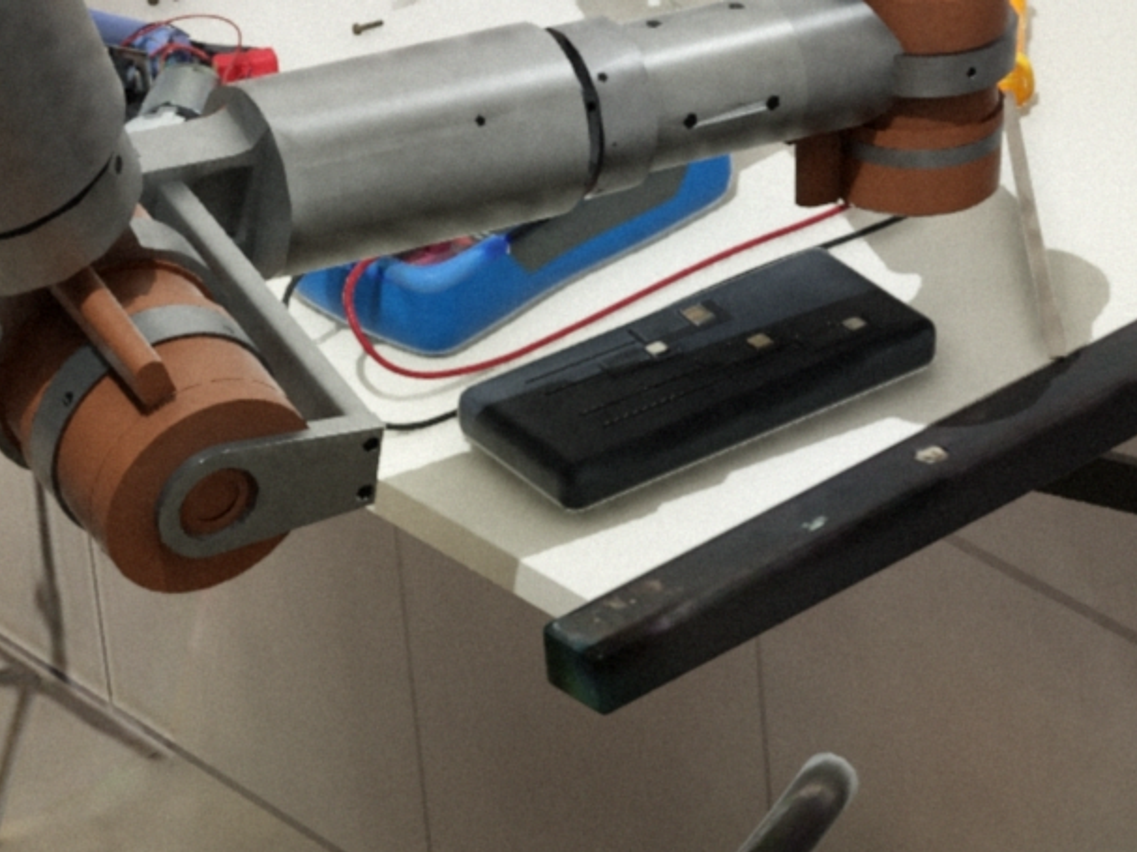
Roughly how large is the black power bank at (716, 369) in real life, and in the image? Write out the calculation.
True size ≈ 14.4 cm
Edge pixels: (496, 459), (897, 297)
Size in pixels = √((897 − 496)² + (459 − 297)²) = 432 px
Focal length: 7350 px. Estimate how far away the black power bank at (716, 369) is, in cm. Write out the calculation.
Distance = focal length × true size ÷ size in pixels = 7350 × 14.4 ÷ 432 = 245.0 cm
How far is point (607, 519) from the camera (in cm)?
227.4
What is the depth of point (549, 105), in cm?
212.6
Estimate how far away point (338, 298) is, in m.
2.377
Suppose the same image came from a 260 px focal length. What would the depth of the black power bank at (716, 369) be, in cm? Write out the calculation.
Distance = focal length × true size ÷ size in pixels = 260 × 14.4 ÷ 432 = 8.7 cm
